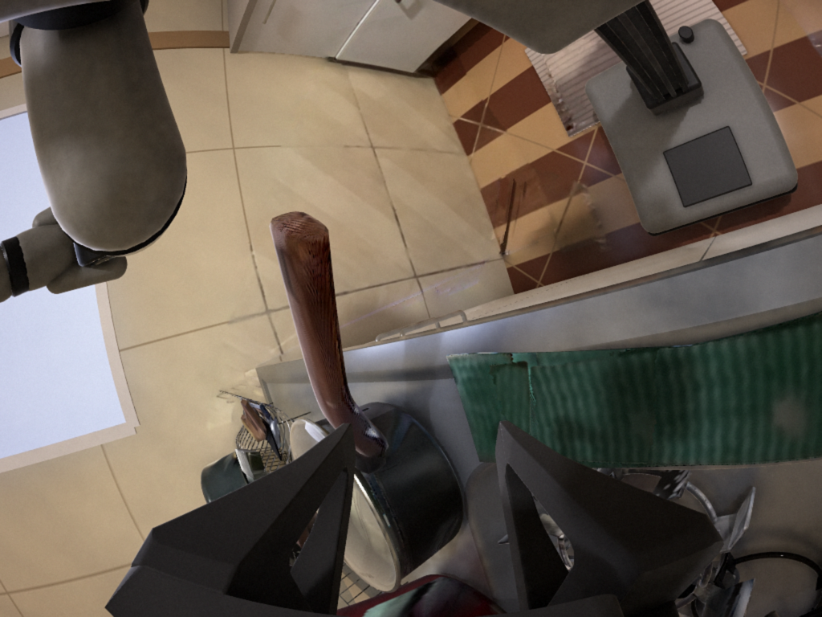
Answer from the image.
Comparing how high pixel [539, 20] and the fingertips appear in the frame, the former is higher.
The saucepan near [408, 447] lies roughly 17.2 centimetres from the fingertips.
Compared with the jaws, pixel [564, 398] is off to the right.
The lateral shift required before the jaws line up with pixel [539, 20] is 8.7 centimetres right.
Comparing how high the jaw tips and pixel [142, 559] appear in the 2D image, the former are higher.
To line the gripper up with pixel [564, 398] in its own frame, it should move 8.1 centimetres right and 3.3 centimetres down.
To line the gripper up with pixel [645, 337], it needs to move 10.3 centimetres right.
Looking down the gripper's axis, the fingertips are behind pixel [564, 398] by 6.7 centimetres.
